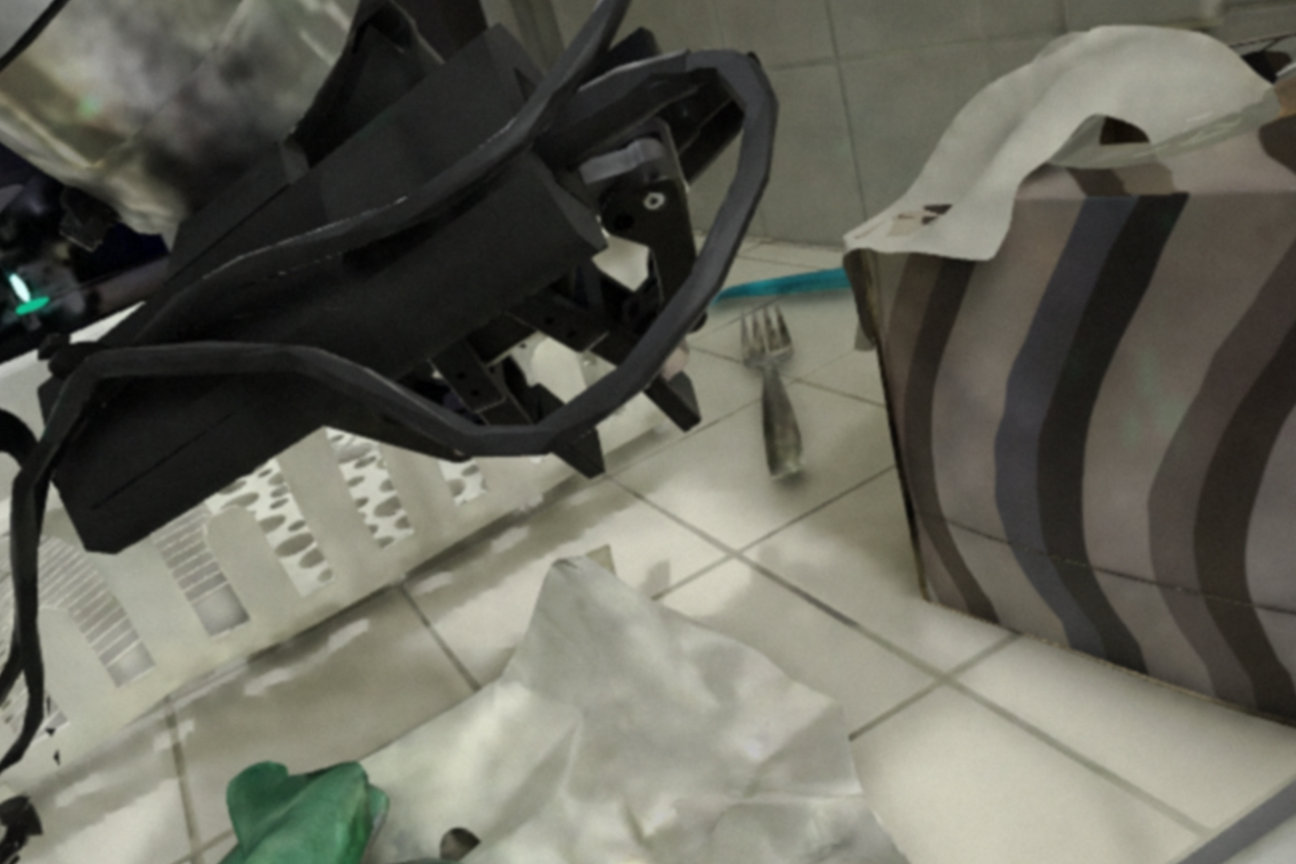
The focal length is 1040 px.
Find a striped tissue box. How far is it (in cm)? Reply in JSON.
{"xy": [1273, 495], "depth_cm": 21.9}
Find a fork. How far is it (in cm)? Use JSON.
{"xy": [790, 451], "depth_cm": 44.4}
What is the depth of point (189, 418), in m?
0.199
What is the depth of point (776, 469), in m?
0.435
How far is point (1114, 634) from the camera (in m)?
0.274
